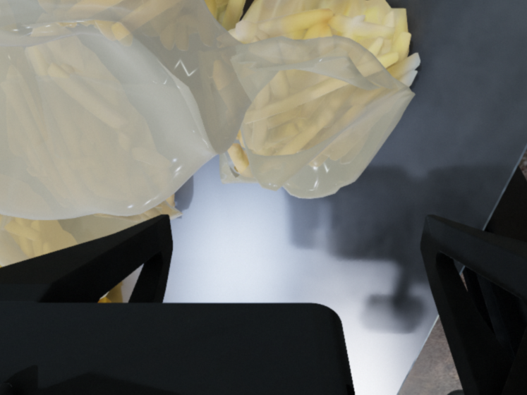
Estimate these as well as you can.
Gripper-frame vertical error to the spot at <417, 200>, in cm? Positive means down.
5.8
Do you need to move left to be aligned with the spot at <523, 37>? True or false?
False.
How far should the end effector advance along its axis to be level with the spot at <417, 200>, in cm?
12.6
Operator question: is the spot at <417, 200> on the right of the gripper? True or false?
True.
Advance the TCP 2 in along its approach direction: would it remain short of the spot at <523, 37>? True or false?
True.
